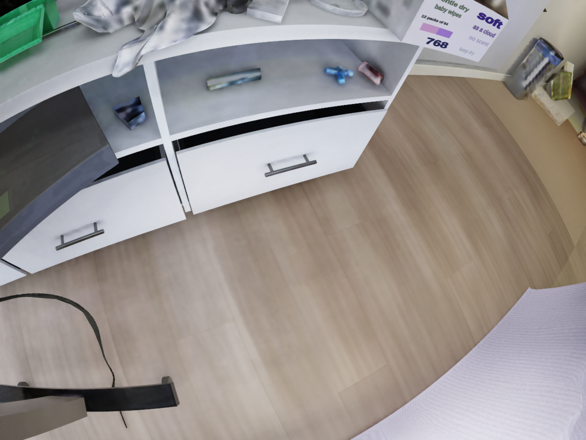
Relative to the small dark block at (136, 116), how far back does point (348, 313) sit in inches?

13.8

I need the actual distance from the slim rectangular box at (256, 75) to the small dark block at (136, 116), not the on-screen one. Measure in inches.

10.4

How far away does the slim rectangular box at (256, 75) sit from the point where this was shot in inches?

21.6

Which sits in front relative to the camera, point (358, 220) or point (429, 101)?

point (358, 220)

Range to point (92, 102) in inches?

18.1

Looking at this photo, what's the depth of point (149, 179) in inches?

19.8

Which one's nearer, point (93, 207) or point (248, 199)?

point (93, 207)

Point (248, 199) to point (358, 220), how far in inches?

14.5

